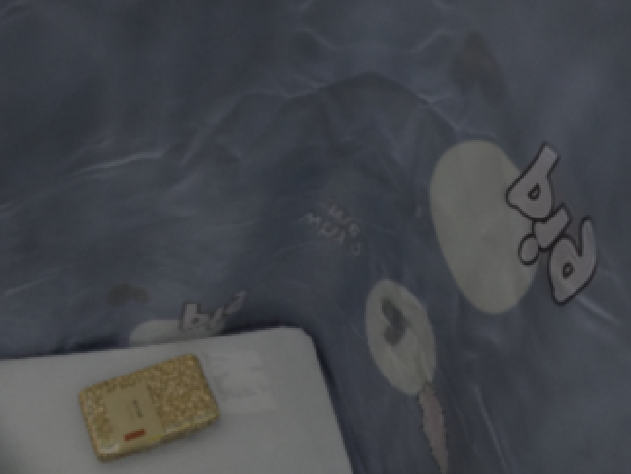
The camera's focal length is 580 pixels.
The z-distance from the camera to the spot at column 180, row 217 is 0.571 metres.
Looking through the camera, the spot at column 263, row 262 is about 0.700 metres away.
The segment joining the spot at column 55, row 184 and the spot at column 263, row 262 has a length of 0.290 metres.
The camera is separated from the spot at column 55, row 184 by 0.473 metres.
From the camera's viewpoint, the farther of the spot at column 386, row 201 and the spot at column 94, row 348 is the spot at column 94, row 348.
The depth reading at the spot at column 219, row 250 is 0.622 metres.
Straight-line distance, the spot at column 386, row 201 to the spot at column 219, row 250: 0.187 metres.
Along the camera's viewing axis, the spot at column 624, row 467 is 0.313 metres out.
